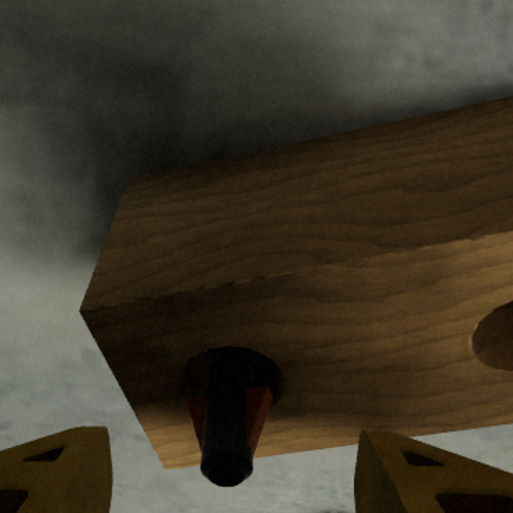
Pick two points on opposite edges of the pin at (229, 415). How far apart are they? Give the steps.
True size ≈ 1.5 cm
Edge pixels: (186, 404), (263, 425)
Apparent size = √((263 − 186)² + (425 − 404)²) = 80 px
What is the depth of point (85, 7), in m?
0.118
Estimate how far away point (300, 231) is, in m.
0.103
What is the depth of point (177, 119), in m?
0.132
